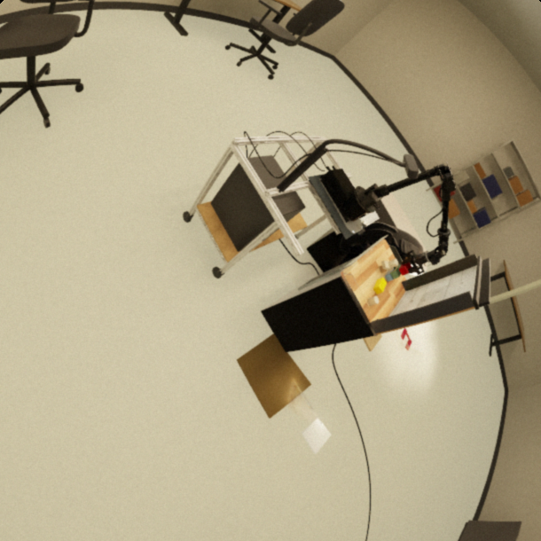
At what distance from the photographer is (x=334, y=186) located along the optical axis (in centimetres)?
86.4

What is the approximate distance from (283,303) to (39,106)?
1615 millimetres

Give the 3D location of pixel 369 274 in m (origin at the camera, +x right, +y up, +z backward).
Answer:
(0.360, -0.014, -0.914)

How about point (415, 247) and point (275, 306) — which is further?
point (415, 247)

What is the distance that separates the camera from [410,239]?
1299 mm

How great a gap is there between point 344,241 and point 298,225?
259mm

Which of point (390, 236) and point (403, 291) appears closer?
point (403, 291)

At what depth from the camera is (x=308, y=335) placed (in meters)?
1.073

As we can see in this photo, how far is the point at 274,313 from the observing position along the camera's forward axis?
1178 mm

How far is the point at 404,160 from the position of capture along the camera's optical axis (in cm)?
57.6

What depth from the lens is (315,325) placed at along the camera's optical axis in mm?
1020

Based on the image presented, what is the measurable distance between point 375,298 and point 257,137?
67.5 cm

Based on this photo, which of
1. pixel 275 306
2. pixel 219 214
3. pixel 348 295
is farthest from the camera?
pixel 275 306

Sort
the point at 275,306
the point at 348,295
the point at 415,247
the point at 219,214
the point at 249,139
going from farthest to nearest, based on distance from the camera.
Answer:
1. the point at 415,247
2. the point at 275,306
3. the point at 219,214
4. the point at 348,295
5. the point at 249,139

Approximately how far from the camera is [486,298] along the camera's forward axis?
1.758 ft

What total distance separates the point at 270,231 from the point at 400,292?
0.615m

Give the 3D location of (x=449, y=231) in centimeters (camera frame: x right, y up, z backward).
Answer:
(60.7, 13.6, -74.7)

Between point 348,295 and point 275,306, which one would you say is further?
point 275,306

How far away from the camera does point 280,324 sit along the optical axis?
46.31 inches

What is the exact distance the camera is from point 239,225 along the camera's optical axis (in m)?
1.004

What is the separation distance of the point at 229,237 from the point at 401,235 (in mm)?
866

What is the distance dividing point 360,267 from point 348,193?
26.2cm

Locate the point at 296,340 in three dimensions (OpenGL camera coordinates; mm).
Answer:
(116, -309, -1139)
